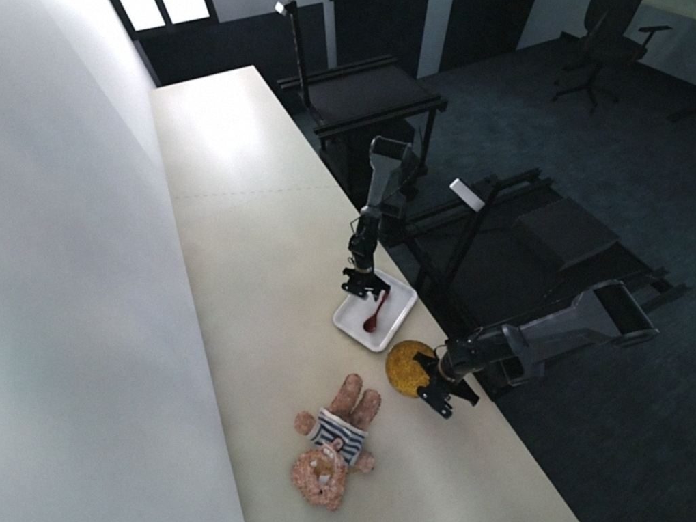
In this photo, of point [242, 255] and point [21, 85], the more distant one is point [242, 255].
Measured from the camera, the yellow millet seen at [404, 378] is 0.77 m away.
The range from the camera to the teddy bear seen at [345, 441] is 0.71 m.
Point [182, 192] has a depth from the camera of 1.35 m.
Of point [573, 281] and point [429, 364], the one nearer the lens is point [429, 364].
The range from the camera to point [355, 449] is 0.72 m.
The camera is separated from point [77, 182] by 0.61 m.
